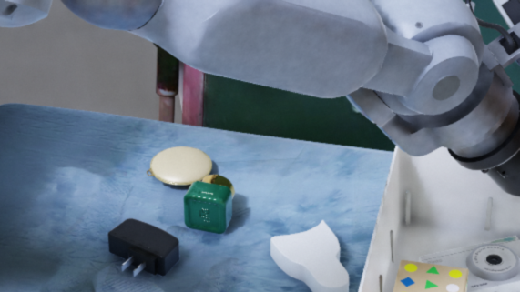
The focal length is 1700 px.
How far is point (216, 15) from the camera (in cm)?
105.7
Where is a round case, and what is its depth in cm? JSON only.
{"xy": [193, 164], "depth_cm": 155.6}
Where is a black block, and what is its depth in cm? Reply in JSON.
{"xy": [139, 248], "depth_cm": 145.6}
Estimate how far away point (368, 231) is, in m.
1.505
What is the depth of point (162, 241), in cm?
146.0
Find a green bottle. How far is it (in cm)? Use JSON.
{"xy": [203, 210], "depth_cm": 149.3}
